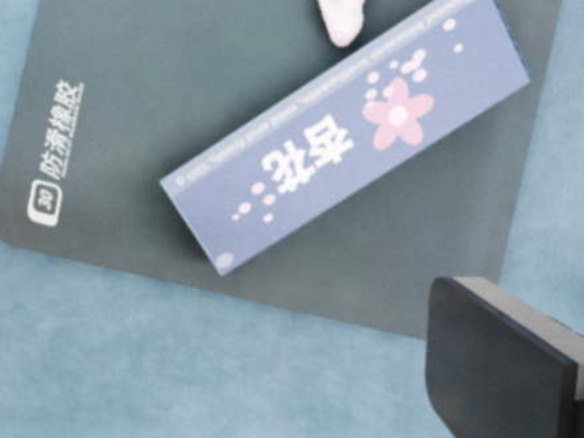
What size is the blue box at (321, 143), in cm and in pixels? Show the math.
Real size ~ 16.0 cm
Edges: (189, 229), (507, 24)
Size in the image = sqrt((507 - 189)**2 + (229 - 24)**2) = 378 px
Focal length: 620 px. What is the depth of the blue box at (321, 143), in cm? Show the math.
Distance from the camera = focal length * real size / size in the image = 620 * 16.0 / 378 = 26.2 cm
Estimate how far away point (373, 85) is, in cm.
26.4
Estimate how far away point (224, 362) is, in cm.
30.6
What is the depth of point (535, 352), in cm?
7.0
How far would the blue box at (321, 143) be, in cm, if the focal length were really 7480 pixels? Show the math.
Distance from the camera = focal length * real size / size in the image = 7480 * 16.0 / 378 = 316.6 cm
